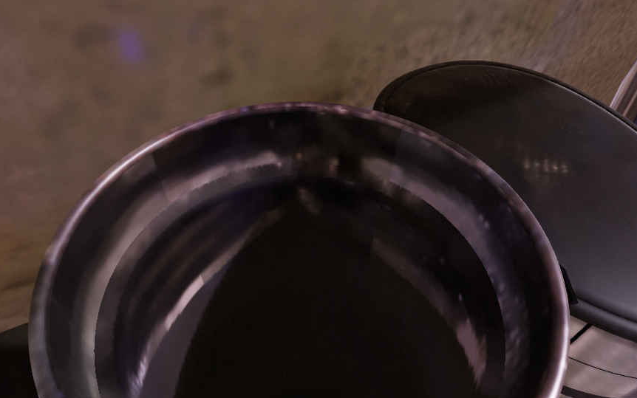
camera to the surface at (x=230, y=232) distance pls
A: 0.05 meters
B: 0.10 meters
B
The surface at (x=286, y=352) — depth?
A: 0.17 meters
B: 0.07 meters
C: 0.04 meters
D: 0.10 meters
A
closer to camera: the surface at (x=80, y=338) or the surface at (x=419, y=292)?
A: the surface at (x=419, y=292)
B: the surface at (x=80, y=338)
B
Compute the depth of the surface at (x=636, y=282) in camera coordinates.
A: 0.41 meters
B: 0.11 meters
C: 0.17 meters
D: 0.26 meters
C
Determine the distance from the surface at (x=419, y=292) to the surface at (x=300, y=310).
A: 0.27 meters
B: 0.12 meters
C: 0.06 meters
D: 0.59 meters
C
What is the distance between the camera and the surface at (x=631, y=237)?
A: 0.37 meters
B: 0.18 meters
B
